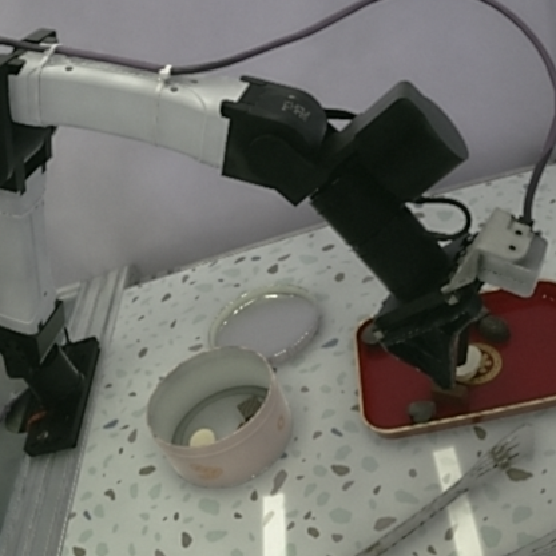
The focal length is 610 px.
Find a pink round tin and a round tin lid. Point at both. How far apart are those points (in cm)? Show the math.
Pink round tin: at (202, 400), depth ~ 68.4 cm
Round tin lid: at (281, 334), depth ~ 72.0 cm
Offset across the image ~ 12.0 cm
Depth offset = 72.0 - 68.4 = 3.6 cm
Total distance = sqrt(offset across the image**2 + depth offset**2) = sqrt(12.0**2 + 3.6**2) = 12.5 cm
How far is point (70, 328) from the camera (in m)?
0.93
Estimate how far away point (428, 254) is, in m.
0.43
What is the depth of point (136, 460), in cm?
66.5
